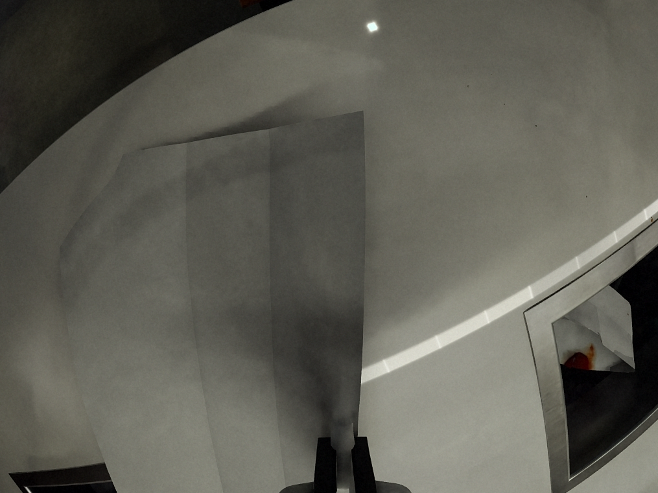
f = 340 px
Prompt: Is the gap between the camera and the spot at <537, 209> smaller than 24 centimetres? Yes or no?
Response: Yes

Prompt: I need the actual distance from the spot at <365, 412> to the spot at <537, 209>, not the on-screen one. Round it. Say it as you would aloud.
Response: Fourteen centimetres

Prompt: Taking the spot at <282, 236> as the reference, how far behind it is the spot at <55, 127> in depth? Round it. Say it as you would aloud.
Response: Eighty-three centimetres

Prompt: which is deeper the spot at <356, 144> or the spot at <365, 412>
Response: The spot at <365, 412>

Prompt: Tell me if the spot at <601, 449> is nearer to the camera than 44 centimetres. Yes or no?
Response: Yes

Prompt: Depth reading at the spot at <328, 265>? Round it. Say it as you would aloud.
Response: Twelve centimetres

